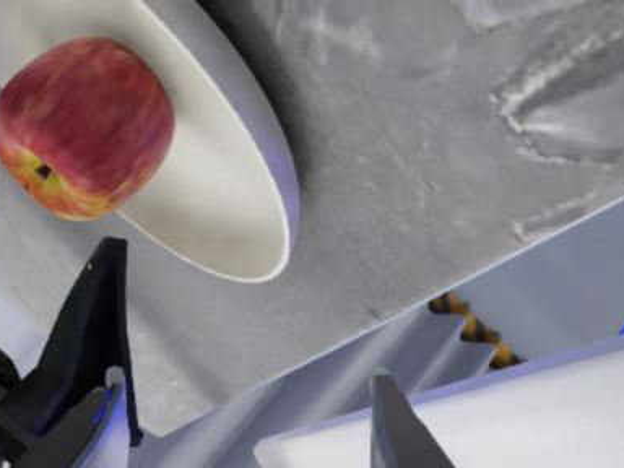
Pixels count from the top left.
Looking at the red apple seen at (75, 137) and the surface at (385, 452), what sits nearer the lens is the surface at (385, 452).
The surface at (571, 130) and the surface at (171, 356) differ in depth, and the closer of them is the surface at (571, 130).
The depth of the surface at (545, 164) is 0.28 m.
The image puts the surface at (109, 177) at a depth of 0.37 m.
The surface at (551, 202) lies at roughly 0.29 m from the camera.
